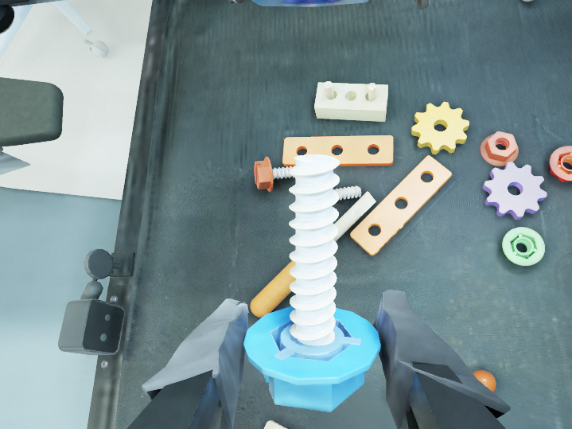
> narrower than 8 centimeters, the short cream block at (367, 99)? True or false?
True
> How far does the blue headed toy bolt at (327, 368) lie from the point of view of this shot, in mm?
Roughly 101 millimeters
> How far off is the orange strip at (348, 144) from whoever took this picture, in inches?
Roughly 17.6 inches
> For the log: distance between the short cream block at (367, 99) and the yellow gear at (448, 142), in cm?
Roughly 9.2 centimeters
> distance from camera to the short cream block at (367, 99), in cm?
Roughly 45.5 centimeters
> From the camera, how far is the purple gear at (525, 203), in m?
Roughly 0.400 meters
